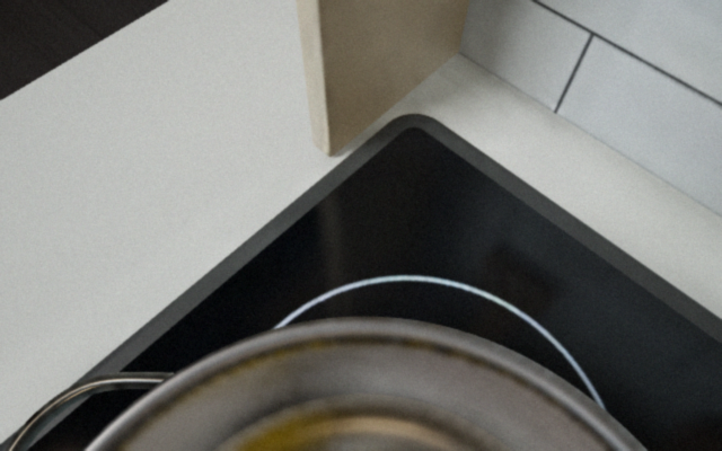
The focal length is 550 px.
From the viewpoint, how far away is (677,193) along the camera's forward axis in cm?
18.6

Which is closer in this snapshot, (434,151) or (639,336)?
(639,336)

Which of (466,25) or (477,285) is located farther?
(466,25)

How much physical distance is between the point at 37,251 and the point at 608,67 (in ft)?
0.624

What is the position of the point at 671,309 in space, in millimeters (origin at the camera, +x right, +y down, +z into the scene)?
(91, 25, 161)

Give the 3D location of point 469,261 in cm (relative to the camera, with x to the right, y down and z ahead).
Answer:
(3.3, 1.1, 16.8)

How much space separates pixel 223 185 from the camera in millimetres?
187

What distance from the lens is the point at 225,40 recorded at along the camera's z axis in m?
0.221

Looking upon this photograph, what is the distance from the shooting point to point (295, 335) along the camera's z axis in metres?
0.104

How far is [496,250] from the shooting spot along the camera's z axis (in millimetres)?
170

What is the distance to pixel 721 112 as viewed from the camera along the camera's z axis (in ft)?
0.519

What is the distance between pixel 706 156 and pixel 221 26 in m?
0.183

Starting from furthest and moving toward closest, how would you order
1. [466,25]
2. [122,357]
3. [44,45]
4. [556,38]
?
[44,45] → [466,25] → [556,38] → [122,357]

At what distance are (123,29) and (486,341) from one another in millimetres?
198

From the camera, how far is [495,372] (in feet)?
0.337

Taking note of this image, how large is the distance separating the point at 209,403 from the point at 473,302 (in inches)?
3.29

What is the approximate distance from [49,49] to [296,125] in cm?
100.1

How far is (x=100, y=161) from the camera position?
19.1 cm

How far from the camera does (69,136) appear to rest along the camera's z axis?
197mm

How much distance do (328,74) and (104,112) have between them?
96 millimetres

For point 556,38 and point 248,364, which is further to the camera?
point 556,38

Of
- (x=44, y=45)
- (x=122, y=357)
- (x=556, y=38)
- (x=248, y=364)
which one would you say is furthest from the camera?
(x=44, y=45)

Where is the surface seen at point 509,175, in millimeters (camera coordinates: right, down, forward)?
(50, -17, 185)
